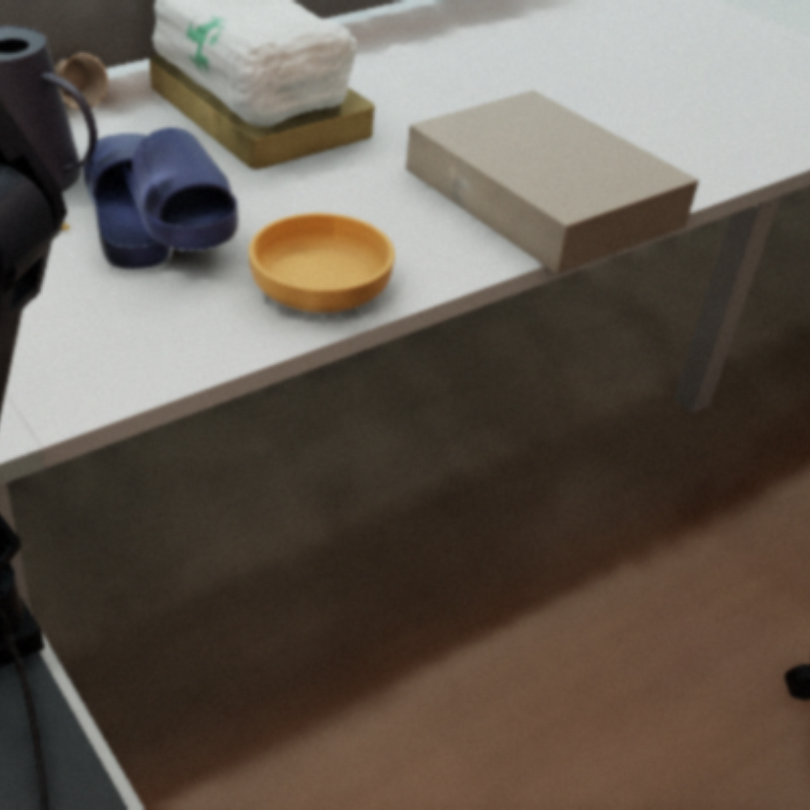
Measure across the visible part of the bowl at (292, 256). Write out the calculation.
True size: about 15.0 cm
Edges: (249, 263), (392, 263)
Size in pixels = 392 - 249 = 143 px
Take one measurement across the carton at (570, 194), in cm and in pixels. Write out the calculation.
True size: about 30.3 cm
Edges: (431, 119), (650, 238)
Size in pixels = sqrt((650 - 431)^2 + (238 - 119)^2) = 249 px
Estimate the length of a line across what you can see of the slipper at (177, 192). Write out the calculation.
True size: about 10.1 cm
Edges: (140, 211), (222, 170)
Size in pixels = sqrt((222 - 140)^2 + (211 - 170)^2) = 92 px
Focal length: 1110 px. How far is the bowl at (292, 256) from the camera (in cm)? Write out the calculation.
Depth = focal length * true size / size in pixels = 1110 * 15.0 / 143 = 116.4 cm
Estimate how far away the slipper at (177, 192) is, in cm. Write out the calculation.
Depth = focal length * true size / size in pixels = 1110 * 10.1 / 92 = 121.9 cm
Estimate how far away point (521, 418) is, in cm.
218.3
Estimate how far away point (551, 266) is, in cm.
122.3
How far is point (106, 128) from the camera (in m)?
1.497
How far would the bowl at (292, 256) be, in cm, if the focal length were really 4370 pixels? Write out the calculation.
Depth = focal length * true size / size in pixels = 4370 * 15.0 / 143 = 458.4 cm
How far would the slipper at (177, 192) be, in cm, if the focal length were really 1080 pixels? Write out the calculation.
Depth = focal length * true size / size in pixels = 1080 * 10.1 / 92 = 118.6 cm
